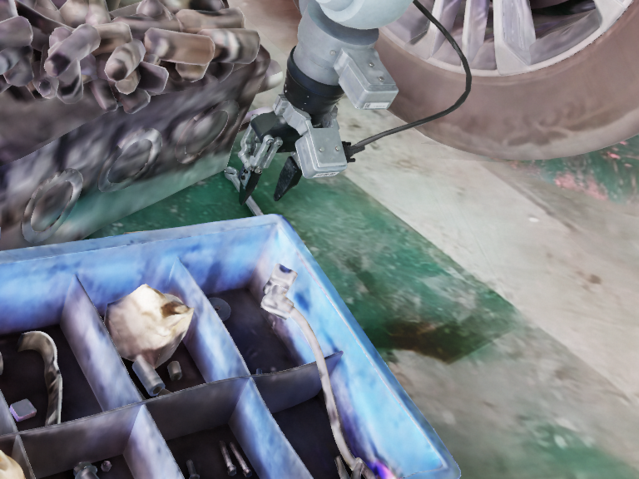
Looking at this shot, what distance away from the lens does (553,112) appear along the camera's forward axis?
1.22m

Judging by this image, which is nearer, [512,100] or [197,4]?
[197,4]

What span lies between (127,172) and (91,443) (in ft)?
1.07

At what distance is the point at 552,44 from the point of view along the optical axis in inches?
47.73

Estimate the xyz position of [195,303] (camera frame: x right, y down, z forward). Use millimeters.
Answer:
(-114, 59, 910)

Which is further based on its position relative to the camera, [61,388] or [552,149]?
[552,149]

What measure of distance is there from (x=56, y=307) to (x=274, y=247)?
0.718ft

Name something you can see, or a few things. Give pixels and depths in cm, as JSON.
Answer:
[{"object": "metal tube", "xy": [140, 366], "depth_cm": 88.3}, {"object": "bent metal bracket", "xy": [44, 341], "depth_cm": 86.5}, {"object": "crumpled beige paper", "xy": [151, 322], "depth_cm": 87.9}, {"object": "pale grey connector", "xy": [286, 276], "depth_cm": 91.1}, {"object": "small rectangular block", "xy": [17, 409], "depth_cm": 81.8}]

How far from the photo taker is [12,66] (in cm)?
80.9

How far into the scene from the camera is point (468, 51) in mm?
1261

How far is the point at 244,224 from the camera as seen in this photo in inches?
37.50

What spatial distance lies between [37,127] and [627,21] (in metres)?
0.67

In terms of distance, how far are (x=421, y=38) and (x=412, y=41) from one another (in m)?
0.01

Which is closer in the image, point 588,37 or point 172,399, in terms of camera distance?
point 172,399

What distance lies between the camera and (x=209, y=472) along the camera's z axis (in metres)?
0.85

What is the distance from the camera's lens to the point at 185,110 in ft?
3.31

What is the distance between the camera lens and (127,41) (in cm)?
89.7

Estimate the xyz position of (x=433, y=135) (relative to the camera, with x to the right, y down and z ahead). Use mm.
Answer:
(155, -142, 1348)
